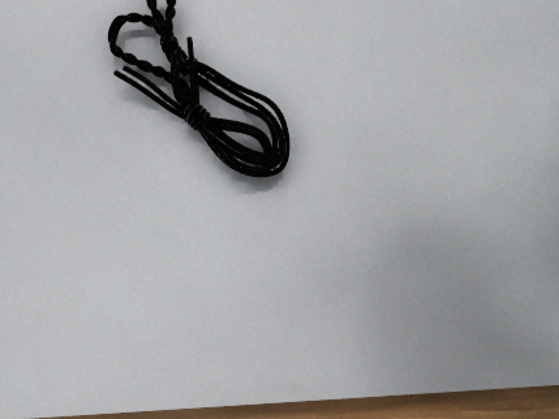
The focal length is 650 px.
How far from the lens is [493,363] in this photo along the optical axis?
0.18 meters

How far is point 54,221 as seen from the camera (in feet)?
0.61

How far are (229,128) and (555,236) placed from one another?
0.10m

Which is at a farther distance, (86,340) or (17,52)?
(17,52)

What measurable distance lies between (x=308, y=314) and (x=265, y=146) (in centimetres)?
4.9

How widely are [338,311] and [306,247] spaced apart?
2.0 centimetres

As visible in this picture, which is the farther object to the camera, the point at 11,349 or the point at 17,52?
the point at 17,52

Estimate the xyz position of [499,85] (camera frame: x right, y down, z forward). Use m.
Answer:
(0.067, -0.038, 0.203)

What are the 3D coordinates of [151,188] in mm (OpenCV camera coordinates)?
(-38, -6, 190)

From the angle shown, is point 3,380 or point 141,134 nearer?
point 3,380

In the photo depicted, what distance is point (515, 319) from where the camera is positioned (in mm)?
185

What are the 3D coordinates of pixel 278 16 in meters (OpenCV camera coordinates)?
(0.000, -0.062, 0.206)

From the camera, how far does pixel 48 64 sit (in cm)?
19.9

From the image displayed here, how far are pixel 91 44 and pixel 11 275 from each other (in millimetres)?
75

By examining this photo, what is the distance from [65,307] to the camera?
0.589ft

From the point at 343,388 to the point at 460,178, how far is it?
7.0 cm

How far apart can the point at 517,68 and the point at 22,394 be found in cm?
17.4

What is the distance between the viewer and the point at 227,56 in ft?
0.66

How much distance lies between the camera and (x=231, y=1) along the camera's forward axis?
0.679 feet

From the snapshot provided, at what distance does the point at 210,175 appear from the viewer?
7.54 inches

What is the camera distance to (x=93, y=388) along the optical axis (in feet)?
0.57
